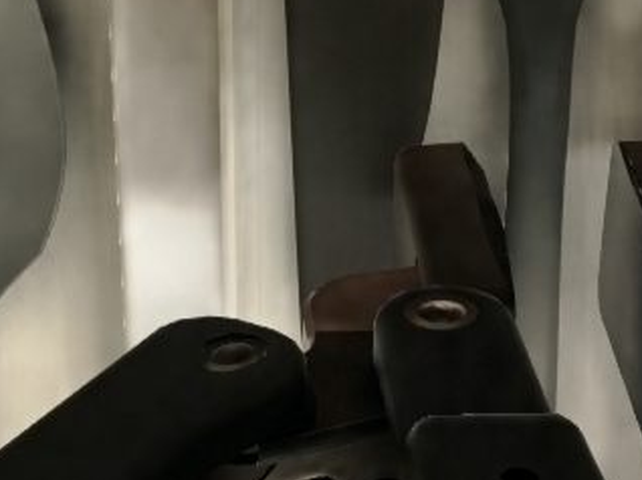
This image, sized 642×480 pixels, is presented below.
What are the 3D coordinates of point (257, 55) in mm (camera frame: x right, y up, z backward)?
(-7, 21, -173)

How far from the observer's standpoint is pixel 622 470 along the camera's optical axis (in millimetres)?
201

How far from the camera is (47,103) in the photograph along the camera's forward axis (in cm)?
16.8

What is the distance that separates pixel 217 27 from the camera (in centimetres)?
14.0

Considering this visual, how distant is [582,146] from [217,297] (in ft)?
0.181

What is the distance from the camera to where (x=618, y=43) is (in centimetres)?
17.8

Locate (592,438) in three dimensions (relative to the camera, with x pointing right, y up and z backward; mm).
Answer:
(36, -26, -202)

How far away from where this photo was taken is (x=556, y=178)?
0.173 meters

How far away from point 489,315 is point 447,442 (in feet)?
0.083

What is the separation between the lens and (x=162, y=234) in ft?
0.486

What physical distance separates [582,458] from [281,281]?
90 mm

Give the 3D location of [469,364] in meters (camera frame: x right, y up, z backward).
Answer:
(0.012, -0.010, -0.120)

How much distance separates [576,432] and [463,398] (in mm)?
12

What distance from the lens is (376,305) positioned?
0.465 feet

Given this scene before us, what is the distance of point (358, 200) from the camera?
0.594 ft

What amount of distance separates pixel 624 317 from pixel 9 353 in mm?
77

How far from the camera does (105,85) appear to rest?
6.80 inches
